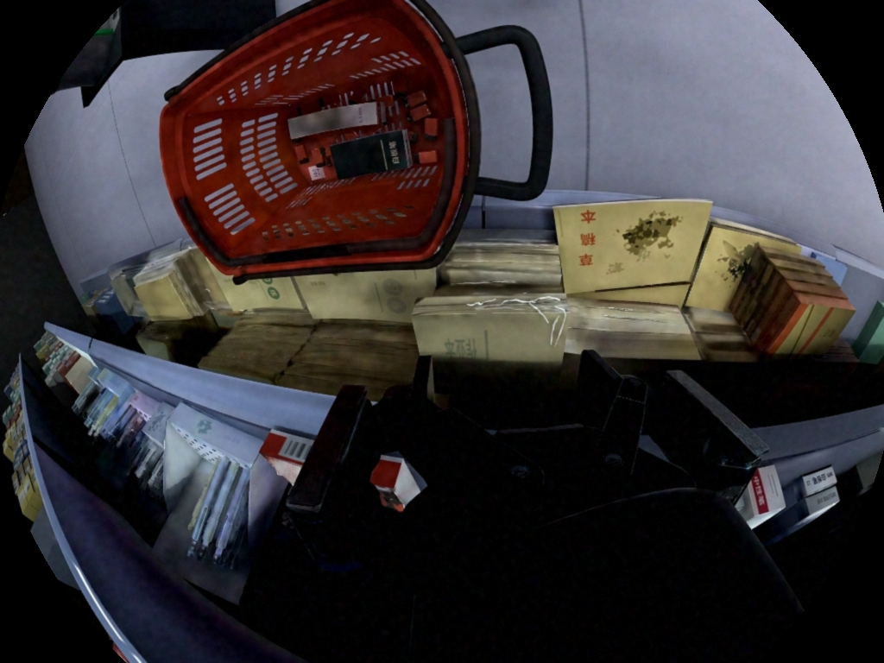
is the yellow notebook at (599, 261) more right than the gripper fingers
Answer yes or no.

Yes

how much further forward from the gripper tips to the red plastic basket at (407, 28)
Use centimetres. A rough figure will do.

Still 13cm.

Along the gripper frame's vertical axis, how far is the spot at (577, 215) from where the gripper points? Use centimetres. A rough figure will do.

Move the gripper 10cm up.

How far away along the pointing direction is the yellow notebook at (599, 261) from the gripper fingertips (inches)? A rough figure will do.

13in along the approach axis.

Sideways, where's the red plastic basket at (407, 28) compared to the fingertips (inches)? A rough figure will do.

About 3in left.

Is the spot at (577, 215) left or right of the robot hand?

Looks like right.

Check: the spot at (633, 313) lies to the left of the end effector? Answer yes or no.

No

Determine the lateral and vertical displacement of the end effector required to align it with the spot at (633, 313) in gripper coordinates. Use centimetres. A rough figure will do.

Go 29cm right and 6cm down.

